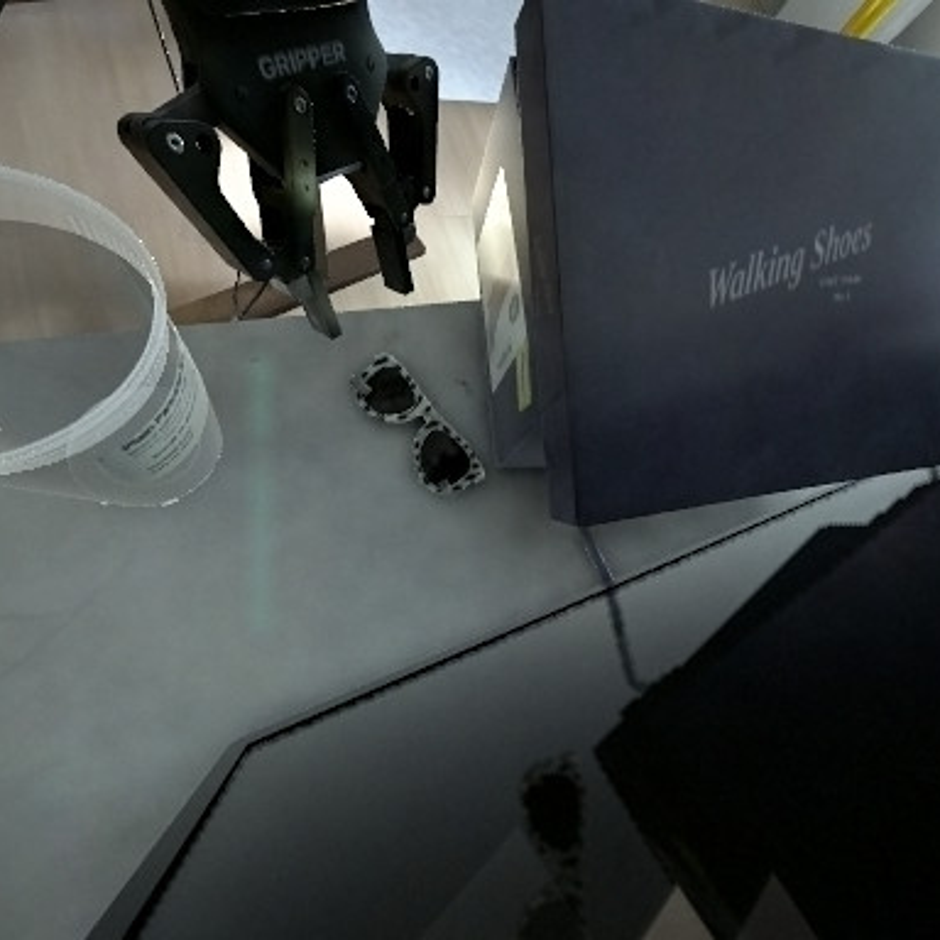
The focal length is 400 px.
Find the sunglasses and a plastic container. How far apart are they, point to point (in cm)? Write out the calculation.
Sunglasses: pixel (446, 461), depth ≈ 29.5 cm
Plastic container: pixel (25, 334), depth ≈ 19.7 cm
Gap in the image plane ≈ 20.6 cm
Depth gap = 29.5 − 19.7 = 9.8 cm
Total distance = √(gap in the image plane² + depth gap²) = √(20.6² + 9.8²) = 22.8 cm
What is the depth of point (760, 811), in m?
0.071
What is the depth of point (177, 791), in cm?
21.5
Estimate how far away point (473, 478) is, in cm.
30.0
